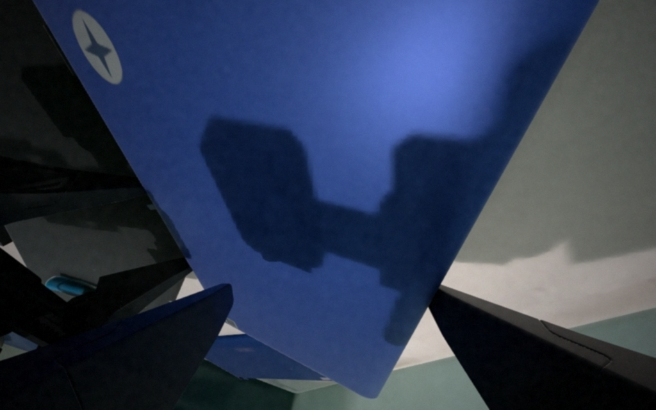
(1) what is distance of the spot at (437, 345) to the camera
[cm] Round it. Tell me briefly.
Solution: The camera sees the spot at (437, 345) at a depth of 23 cm.
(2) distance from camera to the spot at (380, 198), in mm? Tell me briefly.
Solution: The camera is separated from the spot at (380, 198) by 63 mm.
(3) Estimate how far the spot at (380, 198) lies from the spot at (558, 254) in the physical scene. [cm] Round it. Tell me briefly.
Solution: Measured point to point, the spot at (558, 254) and the spot at (380, 198) are 16 cm apart.
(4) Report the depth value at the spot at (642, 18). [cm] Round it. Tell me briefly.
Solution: From the lens, the spot at (642, 18) is about 7 cm away.
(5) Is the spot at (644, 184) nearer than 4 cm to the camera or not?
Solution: No.
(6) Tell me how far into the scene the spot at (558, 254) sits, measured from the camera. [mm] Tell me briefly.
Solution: Seen from the camera, the spot at (558, 254) lies at a depth of 134 mm.
